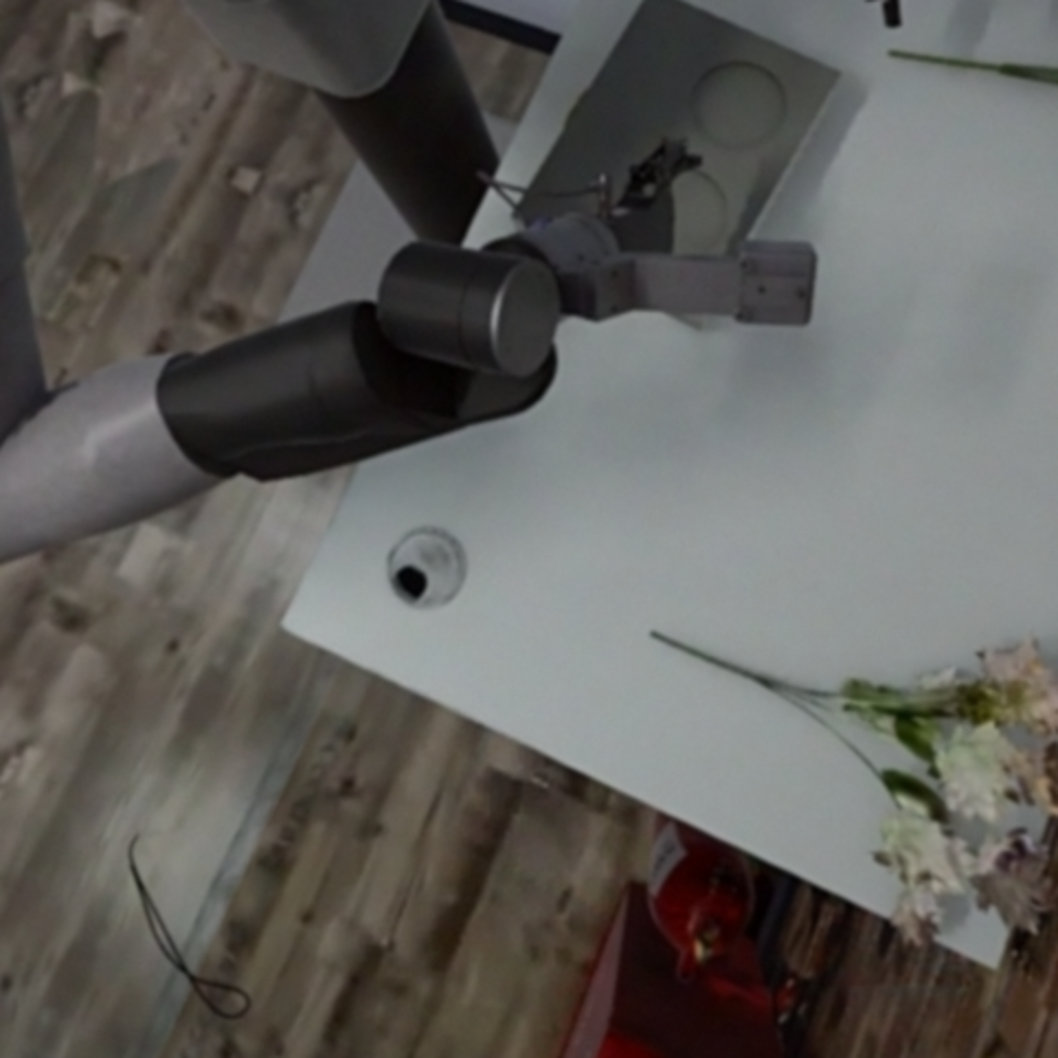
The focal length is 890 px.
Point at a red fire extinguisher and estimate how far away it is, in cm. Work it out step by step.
Position in the image: (685, 865)
Edge pixels: (647, 894), (752, 902)
Span in pixels = √((752 - 647)² + (902 - 894)²) = 105 px
Physical span ≈ 12.4 cm
Distance = focal length · physical span / span in pixels = 890 · 12.4 / 105 = 105.1 cm
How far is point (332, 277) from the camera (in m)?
1.32
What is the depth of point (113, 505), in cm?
47.6
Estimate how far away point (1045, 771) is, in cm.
59.0
